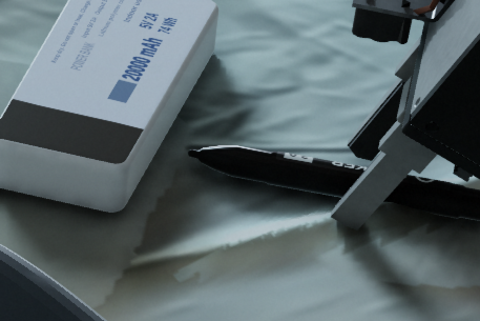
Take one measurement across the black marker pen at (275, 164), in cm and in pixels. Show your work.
Actual size ≈ 1.5 cm
Endpoints: (272, 185), (278, 151)
Apparent size = √((278 − 272)² + (185 − 151)²) = 35 px
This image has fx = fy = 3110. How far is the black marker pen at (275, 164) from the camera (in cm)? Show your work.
Depth = focal length × actual size ÷ apparent size = 3110 × 1.5 ÷ 35 = 133.3 cm
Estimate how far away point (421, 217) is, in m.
1.366
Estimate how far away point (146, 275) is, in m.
1.315
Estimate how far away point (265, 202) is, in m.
1.365
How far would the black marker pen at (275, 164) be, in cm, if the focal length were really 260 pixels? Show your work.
Depth = focal length × actual size ÷ apparent size = 260 × 1.5 ÷ 35 = 11.1 cm
